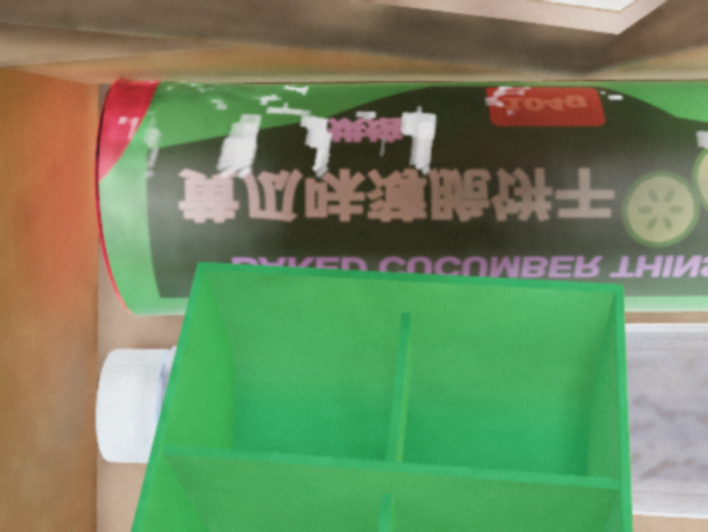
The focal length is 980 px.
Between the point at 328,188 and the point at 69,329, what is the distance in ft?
0.319

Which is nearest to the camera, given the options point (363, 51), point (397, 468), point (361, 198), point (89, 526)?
point (363, 51)

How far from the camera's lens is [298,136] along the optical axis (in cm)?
25.6

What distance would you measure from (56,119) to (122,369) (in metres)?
0.073

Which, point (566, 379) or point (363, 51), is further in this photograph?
point (566, 379)

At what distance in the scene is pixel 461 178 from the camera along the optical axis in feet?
0.827

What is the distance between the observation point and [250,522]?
0.501ft

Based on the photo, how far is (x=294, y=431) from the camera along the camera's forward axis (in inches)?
6.69

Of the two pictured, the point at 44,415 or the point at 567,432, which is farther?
the point at 44,415

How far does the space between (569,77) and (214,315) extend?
17.6 centimetres

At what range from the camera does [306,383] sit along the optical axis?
169 millimetres

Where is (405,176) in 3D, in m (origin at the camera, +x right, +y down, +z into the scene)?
(0.013, -0.023, 0.252)

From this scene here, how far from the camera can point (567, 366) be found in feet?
0.520

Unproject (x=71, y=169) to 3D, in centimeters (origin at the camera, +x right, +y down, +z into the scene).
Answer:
(-8.3, -2.8, 29.0)

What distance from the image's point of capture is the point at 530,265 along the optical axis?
259 mm

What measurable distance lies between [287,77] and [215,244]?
0.062m

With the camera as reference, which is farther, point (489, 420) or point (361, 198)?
point (361, 198)

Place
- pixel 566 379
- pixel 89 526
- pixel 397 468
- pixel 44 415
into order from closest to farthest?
pixel 397 468 < pixel 566 379 < pixel 44 415 < pixel 89 526

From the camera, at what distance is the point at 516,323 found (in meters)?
0.150

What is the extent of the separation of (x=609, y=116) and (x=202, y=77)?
4.53 inches

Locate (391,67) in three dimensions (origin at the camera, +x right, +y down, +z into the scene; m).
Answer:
(0.009, -0.050, 0.247)

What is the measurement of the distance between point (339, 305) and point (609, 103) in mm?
139

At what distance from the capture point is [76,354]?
30.2 centimetres
